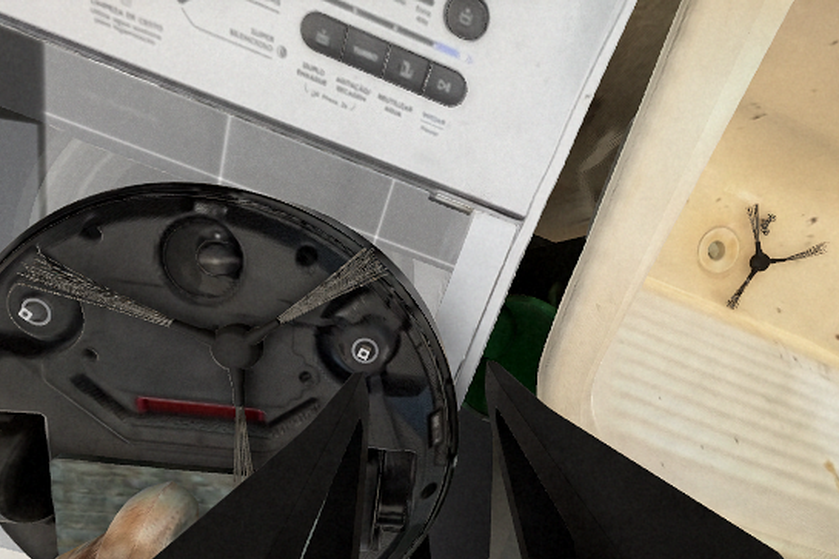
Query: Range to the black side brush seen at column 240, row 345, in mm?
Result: 171 mm
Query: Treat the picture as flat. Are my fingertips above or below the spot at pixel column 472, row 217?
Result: below
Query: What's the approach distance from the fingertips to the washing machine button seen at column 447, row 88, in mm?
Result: 170 mm
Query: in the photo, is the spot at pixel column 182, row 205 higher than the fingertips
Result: yes
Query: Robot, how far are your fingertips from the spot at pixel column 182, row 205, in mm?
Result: 158 mm
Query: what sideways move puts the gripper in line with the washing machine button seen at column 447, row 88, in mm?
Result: 22 mm to the right
